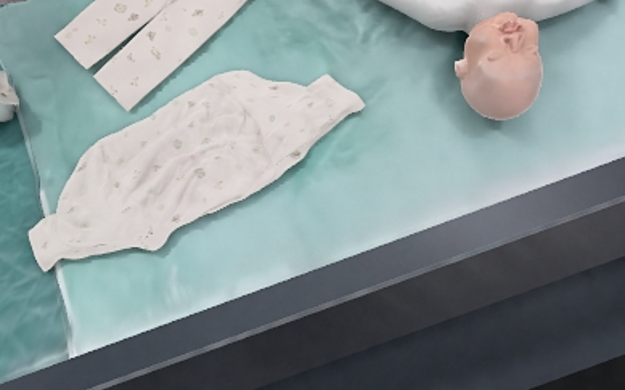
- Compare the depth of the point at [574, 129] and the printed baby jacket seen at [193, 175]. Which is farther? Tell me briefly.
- The point at [574, 129] is more distant.
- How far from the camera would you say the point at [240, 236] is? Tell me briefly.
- Close to 0.715 metres.
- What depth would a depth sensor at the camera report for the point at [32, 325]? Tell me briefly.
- Close to 0.635 metres.
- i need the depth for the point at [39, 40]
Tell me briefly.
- Depth: 0.726 metres.
